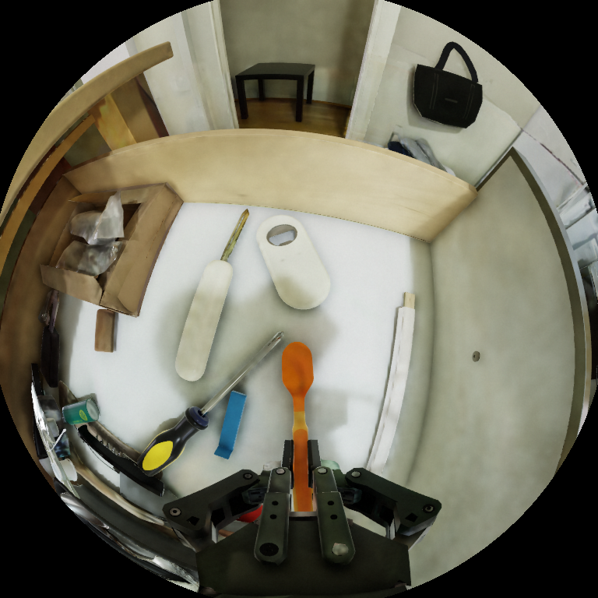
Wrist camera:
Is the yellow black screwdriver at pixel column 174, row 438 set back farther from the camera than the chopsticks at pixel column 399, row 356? no
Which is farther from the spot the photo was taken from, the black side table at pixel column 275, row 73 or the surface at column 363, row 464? the black side table at pixel column 275, row 73
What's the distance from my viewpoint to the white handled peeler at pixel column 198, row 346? 16.1 cm
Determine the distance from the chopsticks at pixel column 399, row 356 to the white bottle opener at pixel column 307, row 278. 11.2 cm
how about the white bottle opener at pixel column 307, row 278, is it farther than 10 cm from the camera yes
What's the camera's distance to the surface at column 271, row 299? 19.4 cm
